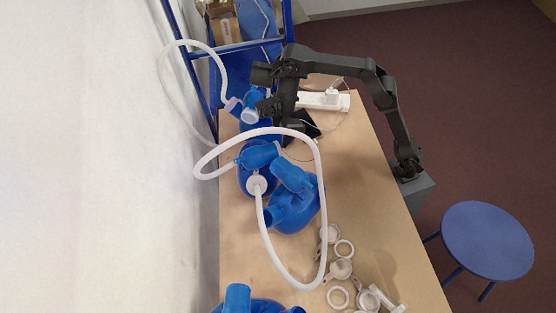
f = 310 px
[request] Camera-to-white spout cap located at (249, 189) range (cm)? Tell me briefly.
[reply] That's 89.9 cm.
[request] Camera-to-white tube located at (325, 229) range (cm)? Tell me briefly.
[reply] That's 90.3 cm.
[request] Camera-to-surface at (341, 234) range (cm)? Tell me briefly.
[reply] That's 93.9 cm.
